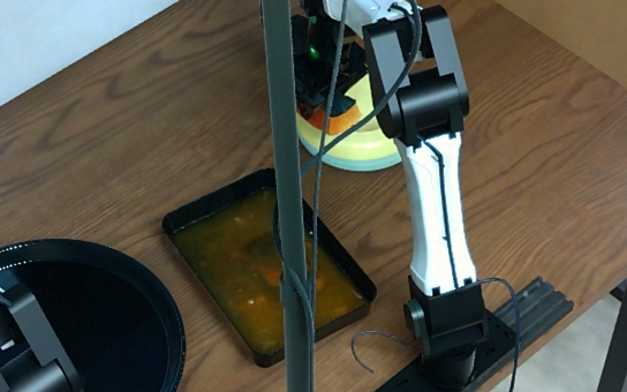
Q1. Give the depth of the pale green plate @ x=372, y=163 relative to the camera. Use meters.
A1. ~2.03 m

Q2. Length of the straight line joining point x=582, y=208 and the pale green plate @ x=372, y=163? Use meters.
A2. ~0.29 m

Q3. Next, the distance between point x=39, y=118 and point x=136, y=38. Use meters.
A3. ~0.21 m

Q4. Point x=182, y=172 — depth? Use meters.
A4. ~2.04 m

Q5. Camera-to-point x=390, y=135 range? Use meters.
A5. ~1.59 m

